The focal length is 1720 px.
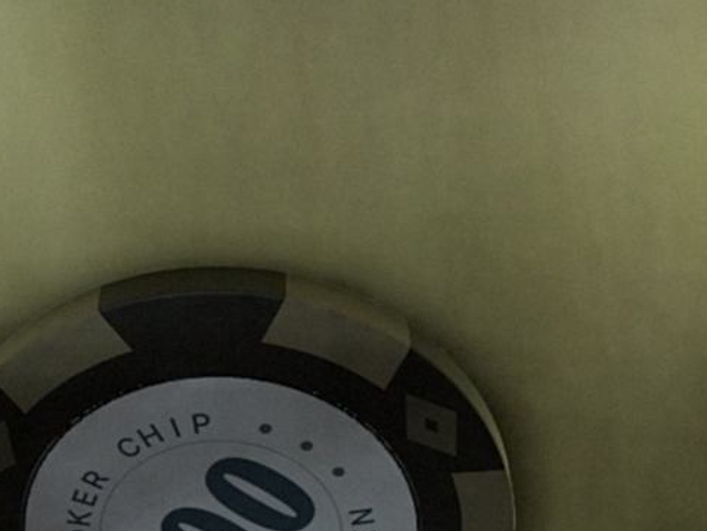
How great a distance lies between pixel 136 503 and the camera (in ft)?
0.381

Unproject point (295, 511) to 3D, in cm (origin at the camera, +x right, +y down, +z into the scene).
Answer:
(-0.4, 1.7, 11.7)

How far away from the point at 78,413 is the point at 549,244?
3.2cm

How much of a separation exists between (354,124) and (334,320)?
1.3 cm

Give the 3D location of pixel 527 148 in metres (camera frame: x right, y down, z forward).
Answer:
(0.011, -0.007, 0.107)

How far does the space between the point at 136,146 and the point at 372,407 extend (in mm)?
23

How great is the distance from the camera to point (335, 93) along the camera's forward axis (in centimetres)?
10.4

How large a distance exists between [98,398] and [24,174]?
0.016 m

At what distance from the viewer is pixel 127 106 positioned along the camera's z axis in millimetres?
104

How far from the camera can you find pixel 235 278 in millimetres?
109

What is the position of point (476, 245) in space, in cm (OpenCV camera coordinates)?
(0.8, -0.1, 11.0)

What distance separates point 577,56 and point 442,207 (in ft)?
0.042

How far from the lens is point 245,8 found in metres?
0.101

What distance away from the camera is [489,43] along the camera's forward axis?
0.103 meters

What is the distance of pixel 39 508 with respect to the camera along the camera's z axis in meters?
0.116

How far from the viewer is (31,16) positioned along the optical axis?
0.101m

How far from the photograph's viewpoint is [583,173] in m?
0.108
